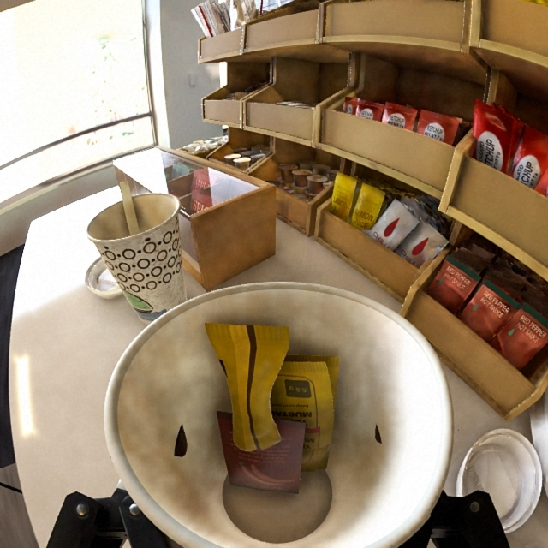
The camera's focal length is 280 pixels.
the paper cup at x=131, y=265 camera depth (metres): 0.200
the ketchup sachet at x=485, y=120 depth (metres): 0.139
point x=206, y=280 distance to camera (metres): 0.292
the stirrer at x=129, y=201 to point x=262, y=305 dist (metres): 0.212
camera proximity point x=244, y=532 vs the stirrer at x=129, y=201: point x=244, y=532
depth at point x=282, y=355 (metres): 0.087
